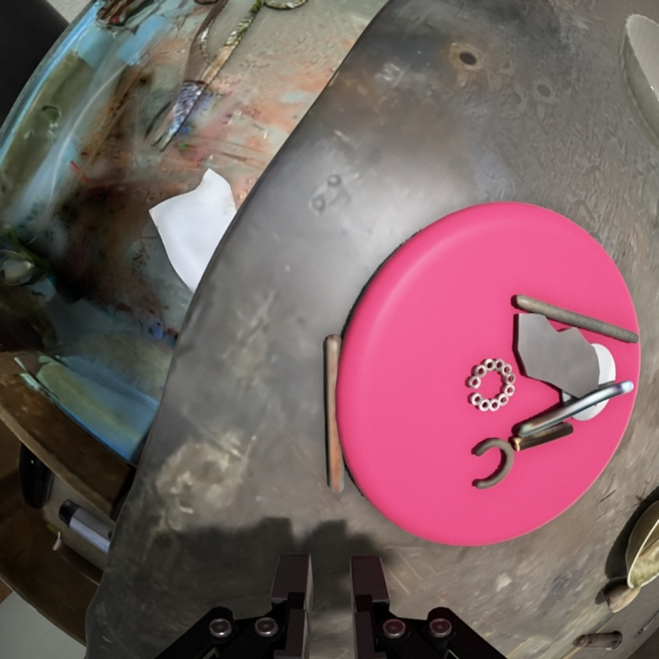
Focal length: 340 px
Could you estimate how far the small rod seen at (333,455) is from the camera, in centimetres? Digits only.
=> 9.9
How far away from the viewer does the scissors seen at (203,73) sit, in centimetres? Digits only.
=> 17.4
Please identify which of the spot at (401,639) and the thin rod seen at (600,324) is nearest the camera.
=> spot at (401,639)
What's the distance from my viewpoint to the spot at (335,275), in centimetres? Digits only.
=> 10.0
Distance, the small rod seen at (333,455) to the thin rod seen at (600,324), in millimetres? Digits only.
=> 99
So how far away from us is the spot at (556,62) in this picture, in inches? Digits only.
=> 3.6
